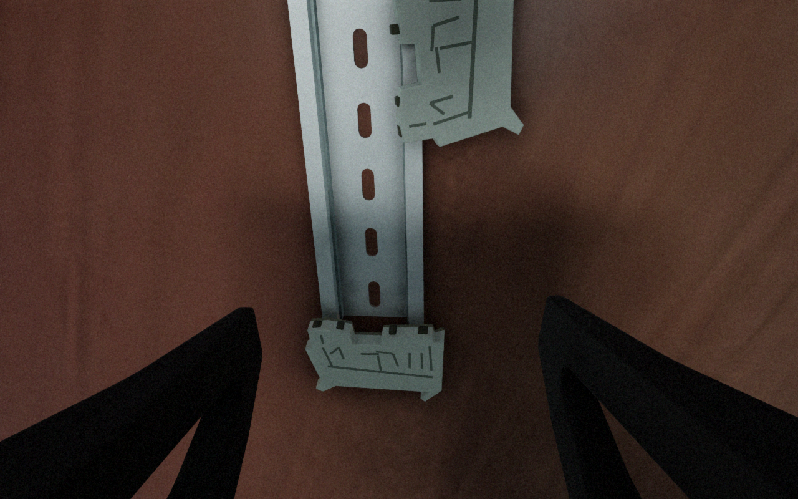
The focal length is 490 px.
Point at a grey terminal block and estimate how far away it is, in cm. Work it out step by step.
Pixel: (374, 358)
Edge pixels: (308, 355), (442, 363)
Apparent size = √((442 - 308)² + (363 - 355)²) = 134 px
Real size ≈ 4.6 cm
Depth = focal length · real size / apparent size = 490 · 4.6 / 134 = 16.8 cm
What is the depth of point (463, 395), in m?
0.19
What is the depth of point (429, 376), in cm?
17.2
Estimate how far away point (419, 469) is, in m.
0.21
